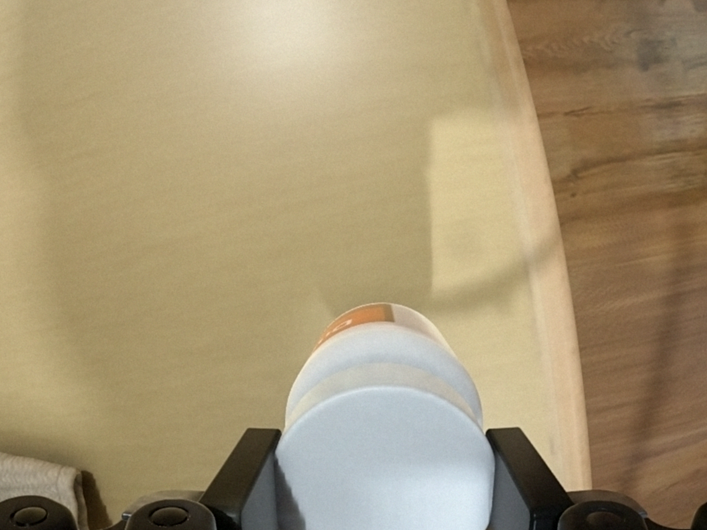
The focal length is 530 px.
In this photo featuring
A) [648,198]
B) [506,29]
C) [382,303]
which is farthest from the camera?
[648,198]

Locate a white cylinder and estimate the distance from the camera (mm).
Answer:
(403, 502), 92 mm

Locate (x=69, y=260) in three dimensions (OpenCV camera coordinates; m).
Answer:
(-0.143, -0.003, 0.241)

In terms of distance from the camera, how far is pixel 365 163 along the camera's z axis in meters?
0.233

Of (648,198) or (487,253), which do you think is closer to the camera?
(487,253)

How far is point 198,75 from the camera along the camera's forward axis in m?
0.235

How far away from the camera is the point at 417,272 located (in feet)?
0.766

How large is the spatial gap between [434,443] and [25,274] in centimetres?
24.2

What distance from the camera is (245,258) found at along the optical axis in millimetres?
237

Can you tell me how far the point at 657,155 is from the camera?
0.972 meters

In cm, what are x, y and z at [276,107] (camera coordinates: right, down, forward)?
(-3.5, -7.2, 23.4)

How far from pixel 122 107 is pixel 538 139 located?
0.658 ft

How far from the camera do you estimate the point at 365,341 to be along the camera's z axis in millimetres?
125

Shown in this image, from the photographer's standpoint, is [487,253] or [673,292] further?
[673,292]

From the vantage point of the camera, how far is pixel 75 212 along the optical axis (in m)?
0.240

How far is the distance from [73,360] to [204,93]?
0.486 feet

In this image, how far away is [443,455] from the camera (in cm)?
9.1

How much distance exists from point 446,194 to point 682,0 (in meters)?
1.171
